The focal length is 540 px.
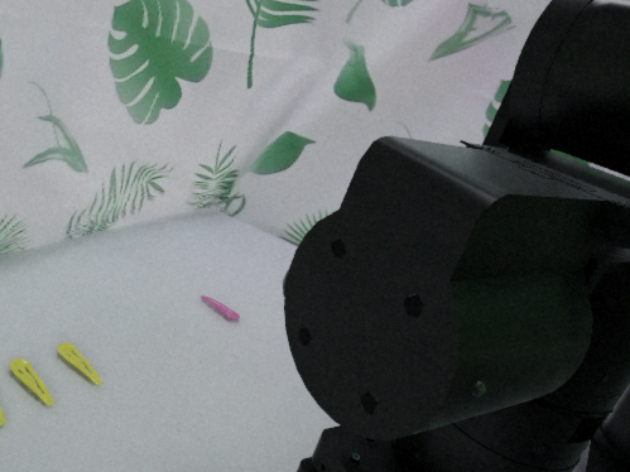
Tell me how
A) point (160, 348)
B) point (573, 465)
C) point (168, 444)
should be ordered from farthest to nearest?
1. point (160, 348)
2. point (168, 444)
3. point (573, 465)

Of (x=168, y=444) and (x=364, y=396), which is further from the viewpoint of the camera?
(x=168, y=444)

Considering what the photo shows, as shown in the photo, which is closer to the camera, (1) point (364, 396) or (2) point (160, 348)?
(1) point (364, 396)

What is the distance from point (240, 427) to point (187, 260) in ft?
0.762

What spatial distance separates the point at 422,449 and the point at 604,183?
111mm

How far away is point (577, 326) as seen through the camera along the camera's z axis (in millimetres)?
151

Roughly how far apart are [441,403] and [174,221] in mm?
553

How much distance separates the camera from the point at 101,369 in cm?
36.0

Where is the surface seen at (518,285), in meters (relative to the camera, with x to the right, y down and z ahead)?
(0.045, 0.011, 0.136)

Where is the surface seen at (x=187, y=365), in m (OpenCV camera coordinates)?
(-0.100, 0.098, 0.399)

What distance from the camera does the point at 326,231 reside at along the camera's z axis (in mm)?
146

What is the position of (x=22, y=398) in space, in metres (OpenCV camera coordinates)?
(-0.183, 0.102, 0.310)

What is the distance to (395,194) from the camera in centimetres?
12.9

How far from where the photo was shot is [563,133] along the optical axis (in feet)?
0.602

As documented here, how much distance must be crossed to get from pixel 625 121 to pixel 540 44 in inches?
1.33

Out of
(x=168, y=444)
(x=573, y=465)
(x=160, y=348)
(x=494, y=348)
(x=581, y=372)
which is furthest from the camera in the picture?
(x=160, y=348)

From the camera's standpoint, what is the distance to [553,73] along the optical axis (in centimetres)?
17.6

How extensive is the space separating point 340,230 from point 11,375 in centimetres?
28.7

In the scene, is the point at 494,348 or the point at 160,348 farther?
the point at 160,348

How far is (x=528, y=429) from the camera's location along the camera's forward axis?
0.190m

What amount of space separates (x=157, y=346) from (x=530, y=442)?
289 millimetres

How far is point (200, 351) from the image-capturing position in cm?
42.1

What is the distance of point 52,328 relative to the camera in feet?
1.239
